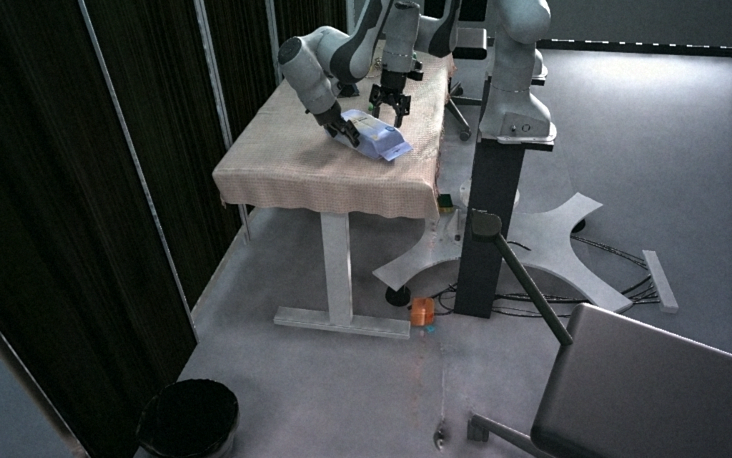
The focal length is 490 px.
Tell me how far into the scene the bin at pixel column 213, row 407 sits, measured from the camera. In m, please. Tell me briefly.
Around 1.50 metres.
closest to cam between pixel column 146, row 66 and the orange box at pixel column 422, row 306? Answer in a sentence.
Pixel column 146, row 66 sits closer.
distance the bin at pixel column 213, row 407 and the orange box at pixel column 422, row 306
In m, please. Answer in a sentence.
The distance is about 0.82 metres.
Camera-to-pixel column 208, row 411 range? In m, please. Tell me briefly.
Somewhere near 1.51 metres.
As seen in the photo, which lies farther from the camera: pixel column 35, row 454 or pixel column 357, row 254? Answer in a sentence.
Pixel column 357, row 254 is further away.
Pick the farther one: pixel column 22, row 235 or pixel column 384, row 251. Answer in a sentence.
Pixel column 384, row 251 lies farther out.
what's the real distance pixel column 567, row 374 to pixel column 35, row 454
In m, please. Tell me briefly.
Close to 1.55 metres.
